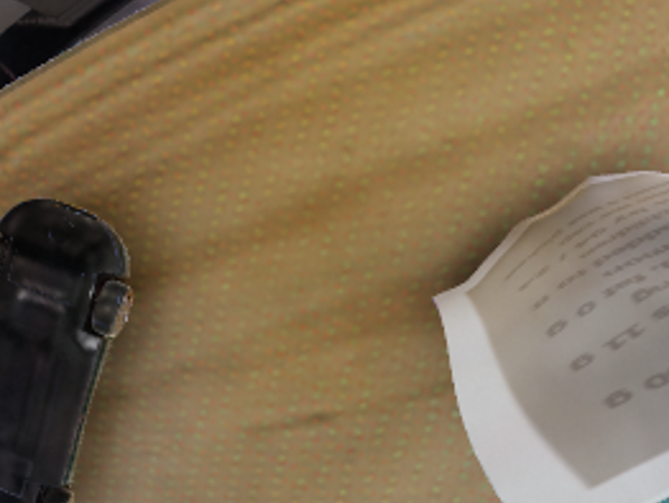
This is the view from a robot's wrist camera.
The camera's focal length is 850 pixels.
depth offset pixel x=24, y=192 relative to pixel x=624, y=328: 2.8 inches
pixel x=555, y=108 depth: 6.3 inches
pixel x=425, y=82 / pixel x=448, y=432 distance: 2.7 inches
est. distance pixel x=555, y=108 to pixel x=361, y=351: 2.4 inches
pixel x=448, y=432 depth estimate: 6.6 inches
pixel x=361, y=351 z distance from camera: 6.5 inches
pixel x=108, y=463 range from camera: 6.6 inches
